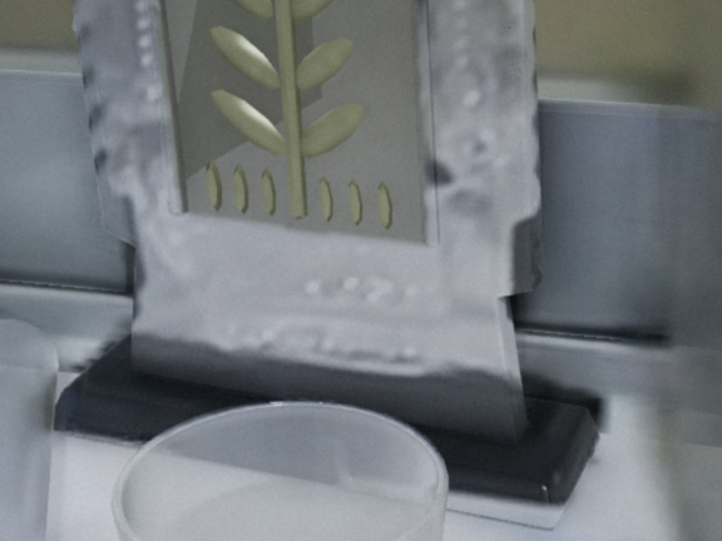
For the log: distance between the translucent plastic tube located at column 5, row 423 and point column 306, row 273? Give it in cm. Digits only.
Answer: 5.2
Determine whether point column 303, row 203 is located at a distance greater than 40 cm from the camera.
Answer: No.
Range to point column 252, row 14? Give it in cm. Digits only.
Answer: 21.6
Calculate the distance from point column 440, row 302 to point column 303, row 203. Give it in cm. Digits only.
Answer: 2.6
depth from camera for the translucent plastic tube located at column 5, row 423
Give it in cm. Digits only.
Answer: 21.7
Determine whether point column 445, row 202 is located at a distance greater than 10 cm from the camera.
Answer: Yes.
